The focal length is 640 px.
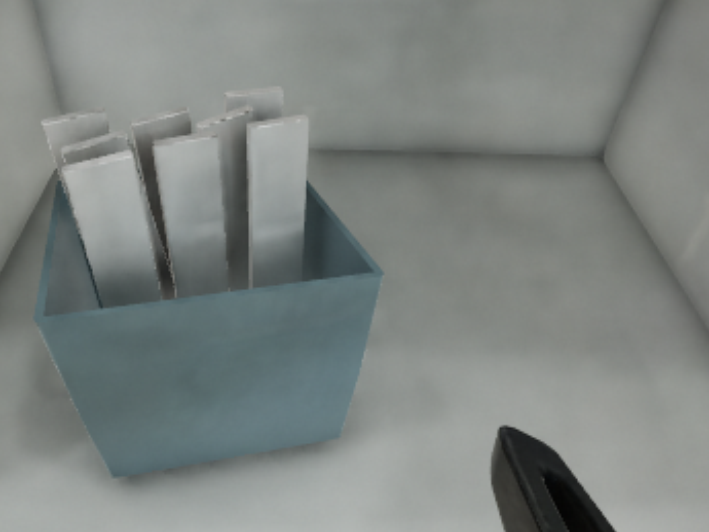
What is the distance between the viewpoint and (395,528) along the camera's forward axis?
0.652 feet

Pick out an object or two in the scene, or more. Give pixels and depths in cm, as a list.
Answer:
- white flat sticks (175, 241): 17.8 cm

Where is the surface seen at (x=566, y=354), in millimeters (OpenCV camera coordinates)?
(77, 32, 254)

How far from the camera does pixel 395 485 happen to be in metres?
0.208

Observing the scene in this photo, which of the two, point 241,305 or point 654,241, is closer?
point 241,305

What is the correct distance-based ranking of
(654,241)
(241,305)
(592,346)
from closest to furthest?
(241,305), (592,346), (654,241)

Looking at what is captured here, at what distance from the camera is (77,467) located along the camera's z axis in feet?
0.652

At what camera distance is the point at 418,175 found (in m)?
0.327

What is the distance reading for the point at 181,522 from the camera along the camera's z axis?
0.191 meters

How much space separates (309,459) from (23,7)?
0.740ft

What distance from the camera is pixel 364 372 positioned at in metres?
0.237

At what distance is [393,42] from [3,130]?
17.9 centimetres

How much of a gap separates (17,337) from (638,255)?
0.860 ft

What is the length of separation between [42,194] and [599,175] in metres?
0.279

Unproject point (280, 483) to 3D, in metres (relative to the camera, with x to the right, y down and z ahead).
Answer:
(-0.025, 0.068, 0.204)

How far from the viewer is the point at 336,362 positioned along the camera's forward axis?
0.177 meters

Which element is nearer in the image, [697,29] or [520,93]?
[697,29]

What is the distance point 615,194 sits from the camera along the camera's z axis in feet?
1.081
